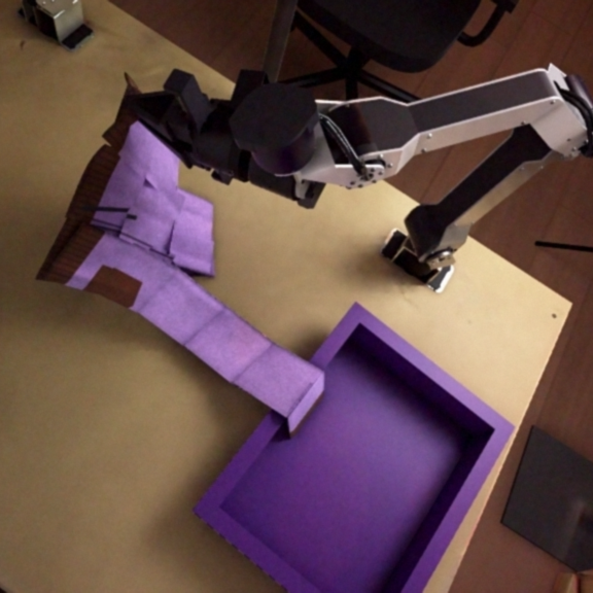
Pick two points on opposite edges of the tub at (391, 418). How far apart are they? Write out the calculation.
Real span ≈ 34.3 cm
Opposite edges: (280, 584), (446, 372)
Span in the image = √((446 − 280)² + (584 − 372)²) = 269 px
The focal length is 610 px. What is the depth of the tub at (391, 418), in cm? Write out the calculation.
Distance = focal length × real span ÷ span in the image = 610 × 34.3 ÷ 269 = 77.8 cm
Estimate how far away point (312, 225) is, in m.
0.951
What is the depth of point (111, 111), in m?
0.951
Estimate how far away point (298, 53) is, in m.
2.078
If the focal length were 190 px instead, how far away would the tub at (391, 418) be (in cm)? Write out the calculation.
Distance = focal length × real span ÷ span in the image = 190 × 34.3 ÷ 269 = 24.2 cm
